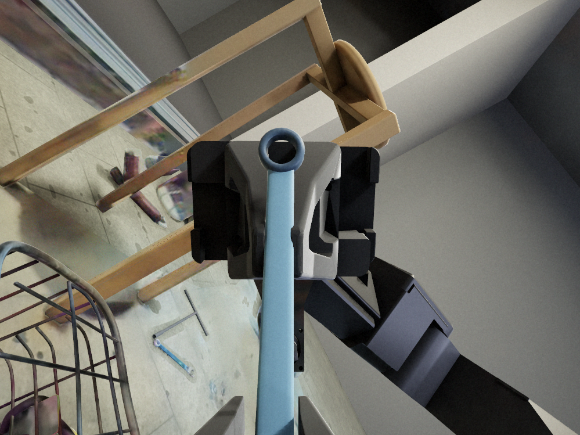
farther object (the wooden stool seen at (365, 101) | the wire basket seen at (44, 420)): The wooden stool
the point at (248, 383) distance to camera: 123 cm
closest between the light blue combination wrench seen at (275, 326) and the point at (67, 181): The light blue combination wrench seen at (275, 326)
